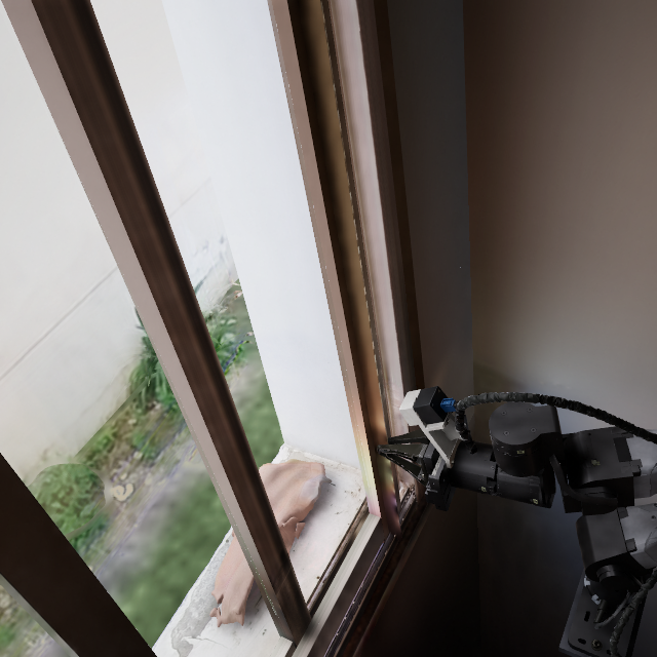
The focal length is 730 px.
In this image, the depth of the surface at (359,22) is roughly 61.1 cm.
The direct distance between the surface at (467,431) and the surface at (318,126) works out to 37.9 cm.
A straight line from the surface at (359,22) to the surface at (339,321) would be 29.0 cm long.
